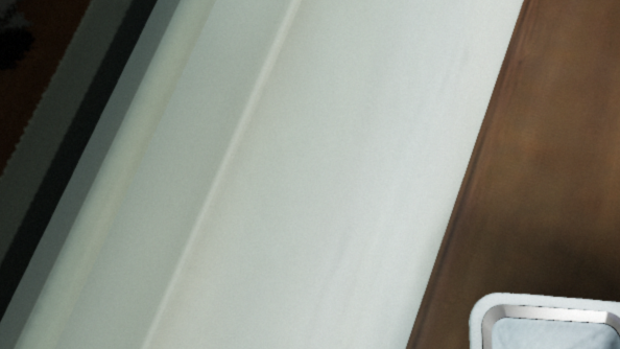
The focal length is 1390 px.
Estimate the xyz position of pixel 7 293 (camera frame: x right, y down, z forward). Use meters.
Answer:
(-0.093, 0.036, 0.442)

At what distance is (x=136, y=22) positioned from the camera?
1.575 feet

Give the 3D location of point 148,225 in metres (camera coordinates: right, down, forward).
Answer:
(-0.054, 0.017, 0.476)

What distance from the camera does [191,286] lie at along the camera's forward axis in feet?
1.575

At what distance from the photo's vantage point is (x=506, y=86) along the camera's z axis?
0.899m

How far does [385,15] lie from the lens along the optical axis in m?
0.625

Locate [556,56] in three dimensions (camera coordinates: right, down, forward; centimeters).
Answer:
(16.2, -7.7, 90.3)

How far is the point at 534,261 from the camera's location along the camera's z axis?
83.7 centimetres

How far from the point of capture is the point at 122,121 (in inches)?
18.45

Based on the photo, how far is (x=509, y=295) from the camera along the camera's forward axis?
2.426 ft

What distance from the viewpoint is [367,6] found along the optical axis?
0.596 m

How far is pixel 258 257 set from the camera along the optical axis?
538 millimetres
